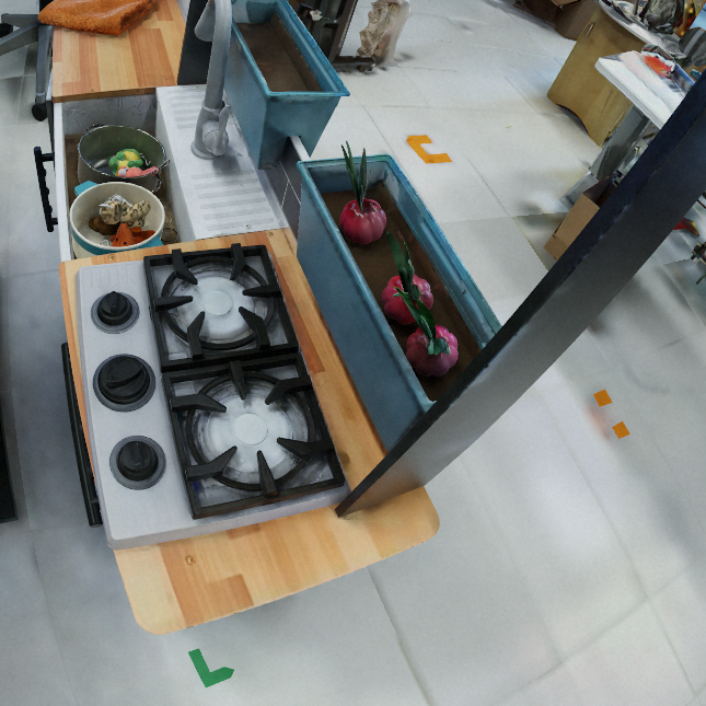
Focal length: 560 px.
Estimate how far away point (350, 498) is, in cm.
44.6
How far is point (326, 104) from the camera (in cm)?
60.7
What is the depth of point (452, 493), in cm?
114.1
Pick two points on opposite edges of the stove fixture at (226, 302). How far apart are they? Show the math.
Physical size ~ 13.6 cm
Edges: (150, 314), (281, 294)
Size in pixels = sqrt((281 - 150)**2 + (314 - 294)**2) = 133 px
